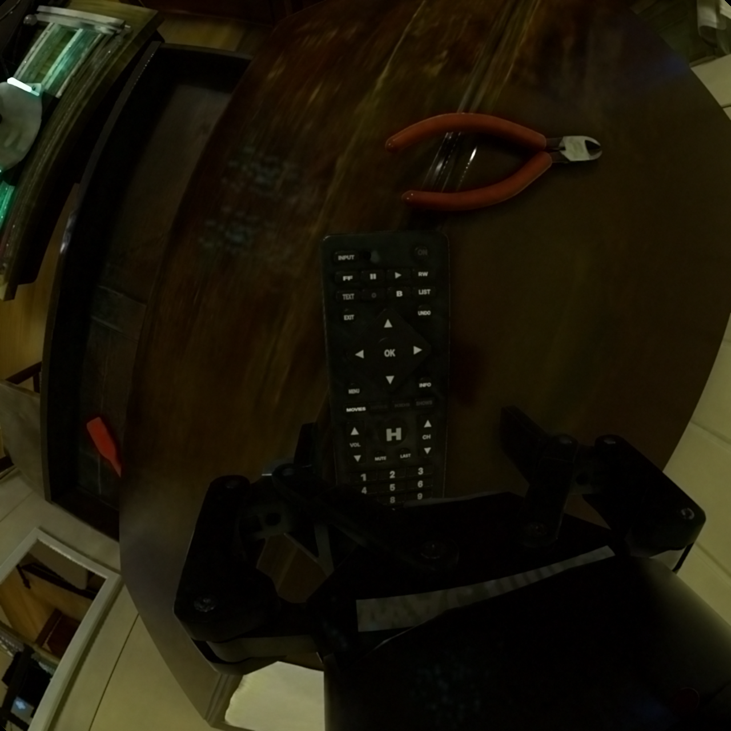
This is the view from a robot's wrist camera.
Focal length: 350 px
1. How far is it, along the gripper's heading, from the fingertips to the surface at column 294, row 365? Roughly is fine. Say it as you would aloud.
four centimetres
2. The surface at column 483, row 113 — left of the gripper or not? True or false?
false
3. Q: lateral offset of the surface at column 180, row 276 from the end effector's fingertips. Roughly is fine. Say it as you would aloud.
twenty centimetres to the left
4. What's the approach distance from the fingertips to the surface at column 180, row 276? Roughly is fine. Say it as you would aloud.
nineteen centimetres
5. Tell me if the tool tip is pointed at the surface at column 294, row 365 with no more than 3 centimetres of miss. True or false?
false
